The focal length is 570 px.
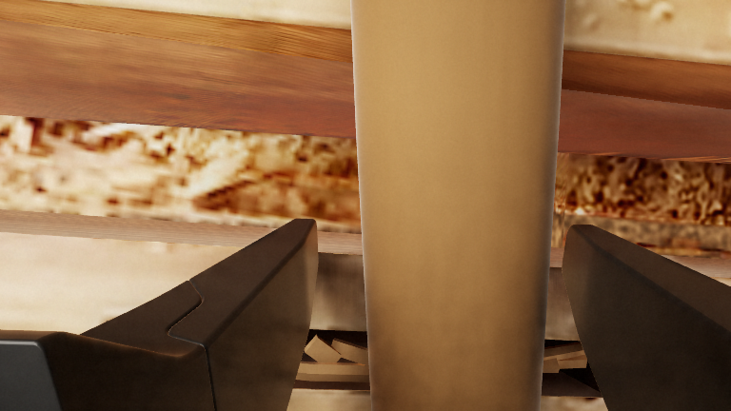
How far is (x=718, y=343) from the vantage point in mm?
64

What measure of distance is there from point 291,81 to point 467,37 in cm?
7.9

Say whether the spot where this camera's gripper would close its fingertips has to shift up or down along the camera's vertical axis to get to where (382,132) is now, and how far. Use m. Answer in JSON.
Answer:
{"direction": "up", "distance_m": 0.019}

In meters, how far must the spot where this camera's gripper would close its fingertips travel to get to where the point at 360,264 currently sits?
0.017

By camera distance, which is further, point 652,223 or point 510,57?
point 652,223

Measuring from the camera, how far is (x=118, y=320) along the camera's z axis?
6.4cm

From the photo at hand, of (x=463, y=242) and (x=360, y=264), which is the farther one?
(x=360, y=264)

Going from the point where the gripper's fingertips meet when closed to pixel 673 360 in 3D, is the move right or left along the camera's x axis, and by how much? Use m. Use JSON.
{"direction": "right", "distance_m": 0.025}

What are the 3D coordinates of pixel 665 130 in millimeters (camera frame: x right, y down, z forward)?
(103, -26, 194)

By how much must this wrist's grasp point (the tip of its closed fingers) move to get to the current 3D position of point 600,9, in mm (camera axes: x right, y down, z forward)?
(38, -52, 16)

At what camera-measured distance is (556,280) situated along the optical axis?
12.3 cm

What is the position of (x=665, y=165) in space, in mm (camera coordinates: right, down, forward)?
(159, -21, 300)

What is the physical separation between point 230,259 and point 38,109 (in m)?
0.185

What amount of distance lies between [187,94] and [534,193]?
0.127m

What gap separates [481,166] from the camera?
0.082 metres

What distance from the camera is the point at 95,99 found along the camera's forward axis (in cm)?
19.5

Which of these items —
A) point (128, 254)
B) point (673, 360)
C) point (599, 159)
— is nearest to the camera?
point (673, 360)

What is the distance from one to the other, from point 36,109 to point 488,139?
209 mm

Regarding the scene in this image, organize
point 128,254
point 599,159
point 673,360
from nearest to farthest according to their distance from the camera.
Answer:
point 673,360 → point 128,254 → point 599,159

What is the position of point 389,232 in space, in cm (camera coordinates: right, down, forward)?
(0.4, 0.4, 8.8)

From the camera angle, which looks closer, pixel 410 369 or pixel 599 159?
pixel 410 369

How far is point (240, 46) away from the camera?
120 millimetres

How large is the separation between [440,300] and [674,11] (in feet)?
0.308

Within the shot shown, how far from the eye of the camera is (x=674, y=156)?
27.9 cm

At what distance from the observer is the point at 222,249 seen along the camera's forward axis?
4.38 inches

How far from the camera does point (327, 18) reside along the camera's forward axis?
115 mm
